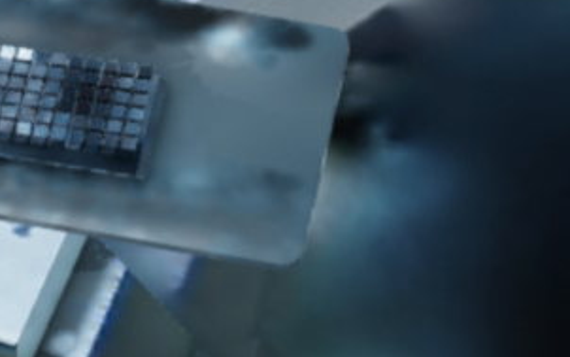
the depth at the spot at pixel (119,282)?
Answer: around 17 feet
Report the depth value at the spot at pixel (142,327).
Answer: around 17 feet
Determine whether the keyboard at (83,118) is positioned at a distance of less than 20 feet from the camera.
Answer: yes
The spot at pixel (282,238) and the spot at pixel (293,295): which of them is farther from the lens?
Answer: the spot at pixel (293,295)
